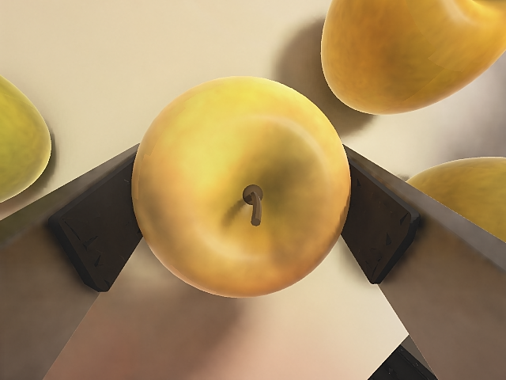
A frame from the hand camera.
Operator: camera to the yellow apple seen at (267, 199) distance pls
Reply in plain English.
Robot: From the lens, the yellow apple seen at (267, 199) is about 5.4 centimeters away.
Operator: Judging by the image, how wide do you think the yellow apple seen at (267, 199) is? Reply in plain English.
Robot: Edge to edge, the yellow apple seen at (267, 199) spans 5.7 centimeters.
